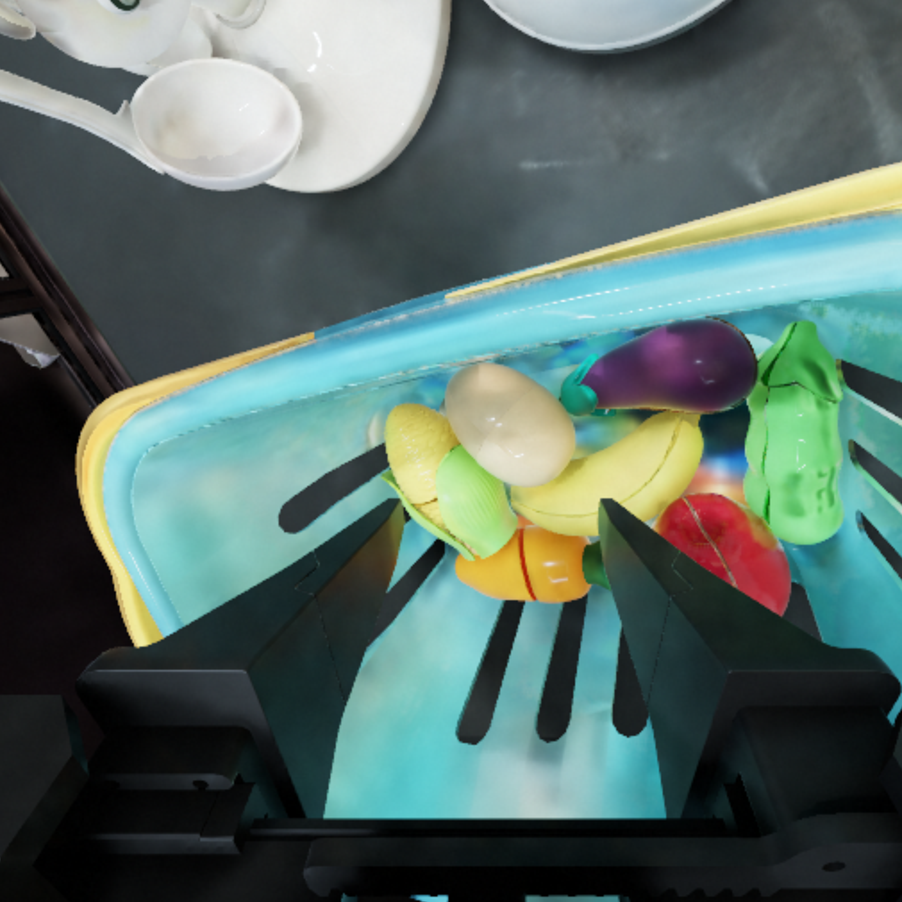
* **gripper opening for the toy food located at <542, 452>:** 4 cm
* **lens-to-green vegetable located at <801, 481> distance:** 16 cm
* **approx. length of the green vegetable located at <801, 481>:** 8 cm
* **the toy food located at <542, 452> → the toy ladle located at <218, 118> length:** 18 cm
